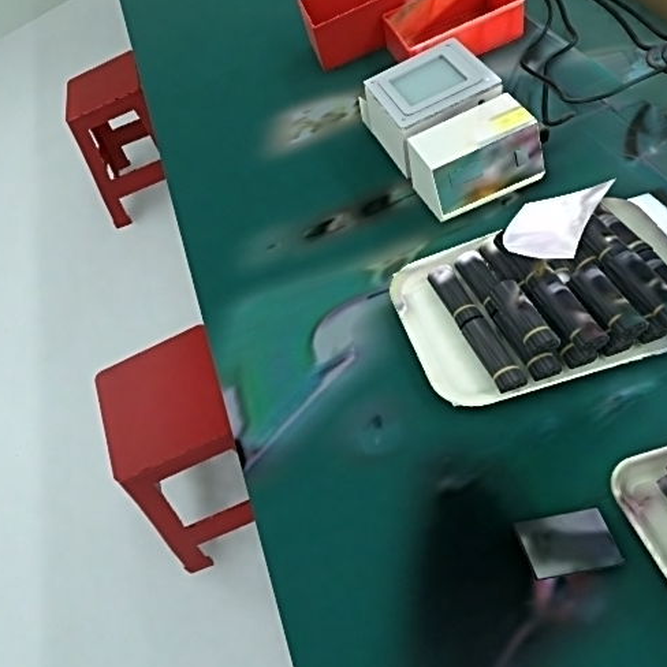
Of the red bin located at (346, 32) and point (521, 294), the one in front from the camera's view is point (521, 294).
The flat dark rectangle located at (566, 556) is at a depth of 0.575 m.
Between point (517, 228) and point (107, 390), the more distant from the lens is point (107, 390).
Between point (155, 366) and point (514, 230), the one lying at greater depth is point (155, 366).
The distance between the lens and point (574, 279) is 0.713 m.
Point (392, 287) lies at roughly 0.785 m from the camera.
